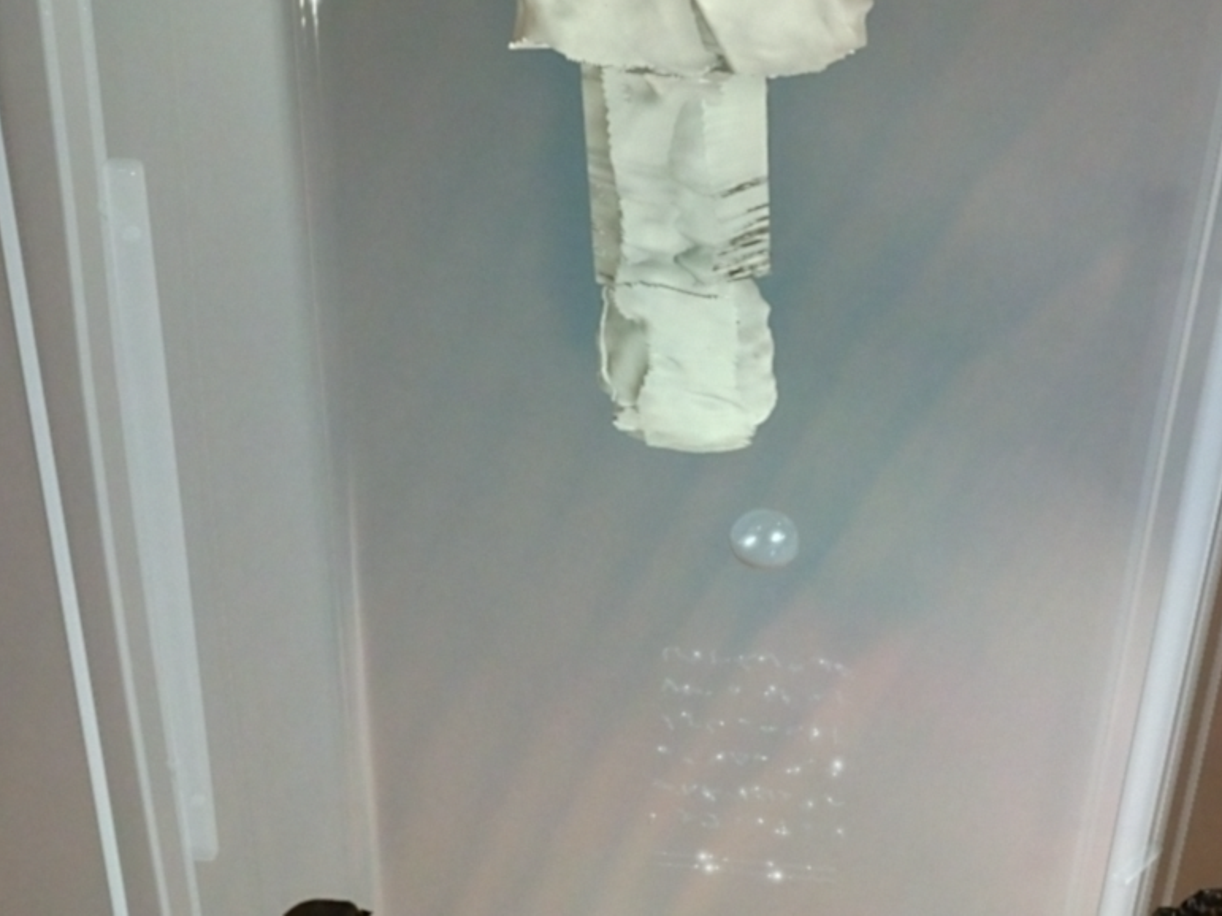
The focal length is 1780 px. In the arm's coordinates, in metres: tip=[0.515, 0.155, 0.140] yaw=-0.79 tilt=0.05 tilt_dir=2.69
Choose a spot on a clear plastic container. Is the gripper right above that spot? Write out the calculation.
Clear plastic container: pixel (1173, 650)
Spot straight below the gripper: (842, 157)
Gap right in the picture ≈ 0.042 m
Gap up in the picture ≈ -0.064 m
Picture right, in the arm's axes = (cos(yaw), sin(yaw)) = (cos(-0.79), sin(-0.79)) = (0.704, -0.710)
Picture up, in the arm's axes = (-sin(yaw), cos(yaw)) = (0.710, 0.704)
Move = gap right × picture right + gap up × picture up = 0.042 × (0.704, -0.710) + (-0.064) × (0.710, 0.704) = (-0.016, -0.075) m
New position = tip + move = (0.515, 0.155) + (-0.016, -0.075) = (0.499, 0.080) m
Distance to move = √((-0.016)² + (-0.075)²) = 0.077 m
Lined up (within 0.02 m)? 0.077 ≥ 0.02, so no
